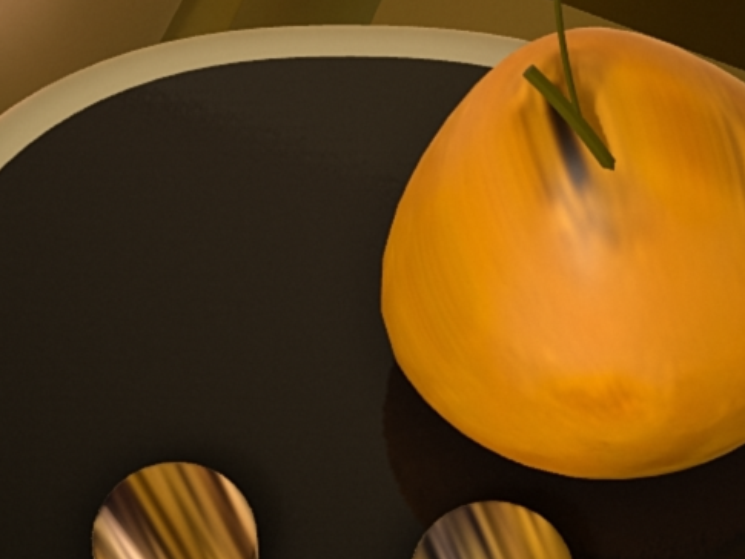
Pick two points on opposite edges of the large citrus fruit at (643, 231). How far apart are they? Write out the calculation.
True size ≈ 9.0 cm
Edge pixels: (497, 452), (743, 82)
Size in pixels = √((743 − 497)² + (452 − 82)²) = 444 px
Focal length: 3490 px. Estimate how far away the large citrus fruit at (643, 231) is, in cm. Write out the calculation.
Distance = focal length × true size ÷ size in pixels = 3490 × 9.0 ÷ 444 = 70.7 cm
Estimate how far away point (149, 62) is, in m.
0.79
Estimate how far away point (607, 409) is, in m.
0.69
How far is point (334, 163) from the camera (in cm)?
77.5
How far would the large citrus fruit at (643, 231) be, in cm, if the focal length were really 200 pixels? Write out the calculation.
Distance = focal length × true size ÷ size in pixels = 200 × 9.0 ÷ 444 = 4.1 cm
